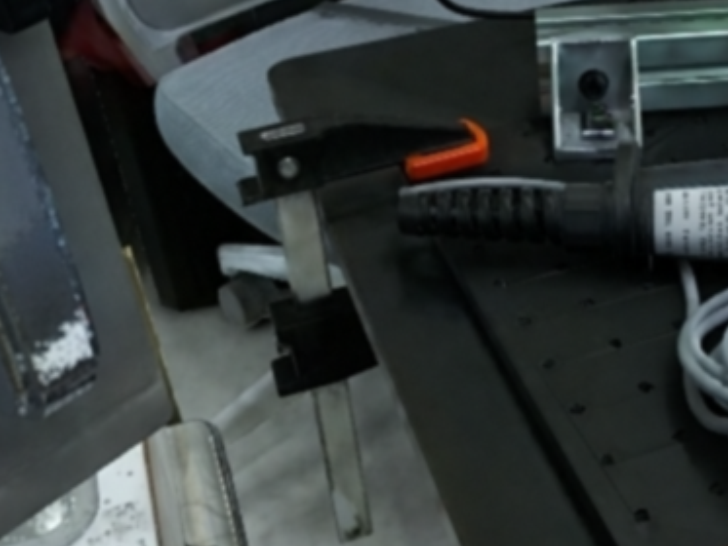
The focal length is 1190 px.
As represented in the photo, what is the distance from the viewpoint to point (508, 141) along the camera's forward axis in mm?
538

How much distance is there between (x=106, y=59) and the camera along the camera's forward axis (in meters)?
1.43

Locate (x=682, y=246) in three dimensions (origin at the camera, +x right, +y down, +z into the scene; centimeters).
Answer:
(11.6, -0.9, 42.5)

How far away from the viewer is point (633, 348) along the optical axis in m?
0.41

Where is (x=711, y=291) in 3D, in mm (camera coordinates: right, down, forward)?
(129, 7, 432)

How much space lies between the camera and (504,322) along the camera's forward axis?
17.12 inches

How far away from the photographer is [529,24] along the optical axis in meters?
0.66

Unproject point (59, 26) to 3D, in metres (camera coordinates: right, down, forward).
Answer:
(-0.334, -0.277, 1.386)

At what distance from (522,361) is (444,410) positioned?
0.03m

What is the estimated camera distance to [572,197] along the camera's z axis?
1.440ft

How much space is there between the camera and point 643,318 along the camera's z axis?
1.396ft

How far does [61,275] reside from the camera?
226 mm

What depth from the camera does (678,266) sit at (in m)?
0.44
